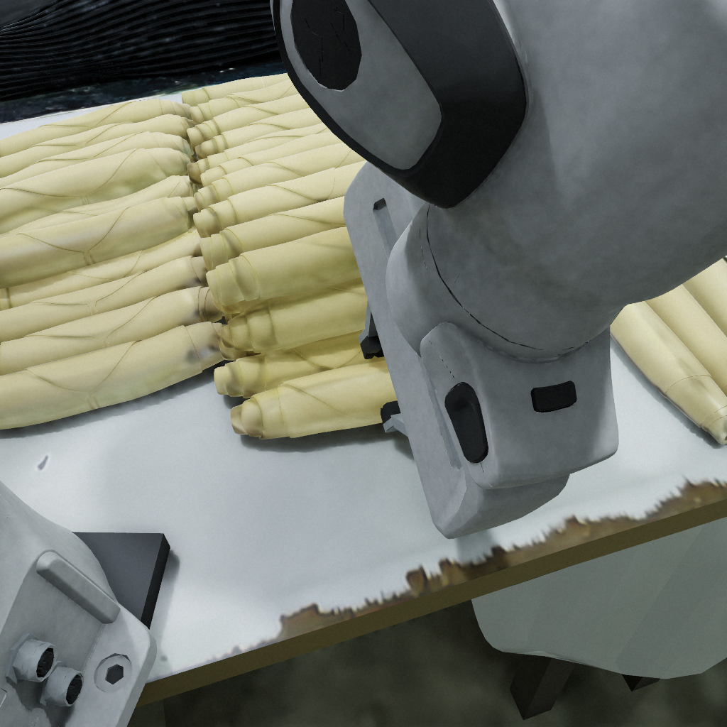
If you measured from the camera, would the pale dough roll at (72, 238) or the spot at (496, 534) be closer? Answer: spot at (496, 534)
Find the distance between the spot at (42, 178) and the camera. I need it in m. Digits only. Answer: 0.521
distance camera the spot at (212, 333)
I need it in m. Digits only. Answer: 0.451
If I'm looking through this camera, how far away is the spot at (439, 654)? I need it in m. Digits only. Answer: 1.166
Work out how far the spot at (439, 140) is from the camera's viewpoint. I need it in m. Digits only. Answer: 0.196
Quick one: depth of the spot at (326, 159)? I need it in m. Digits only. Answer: 0.506
